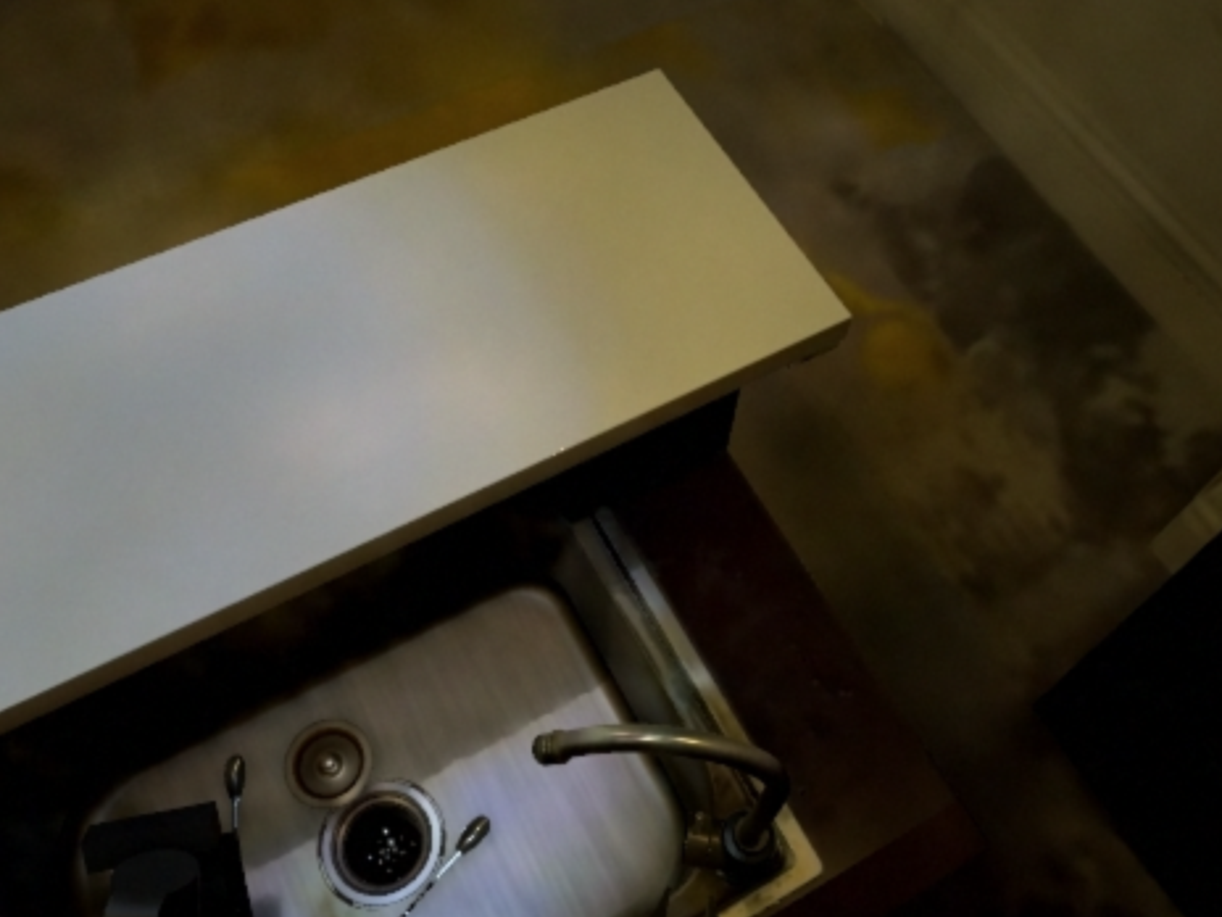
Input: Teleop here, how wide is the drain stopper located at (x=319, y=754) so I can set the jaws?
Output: 8.1cm
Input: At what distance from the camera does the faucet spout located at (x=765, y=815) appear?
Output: 77.1cm
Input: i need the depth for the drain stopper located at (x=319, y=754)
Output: 110.7cm
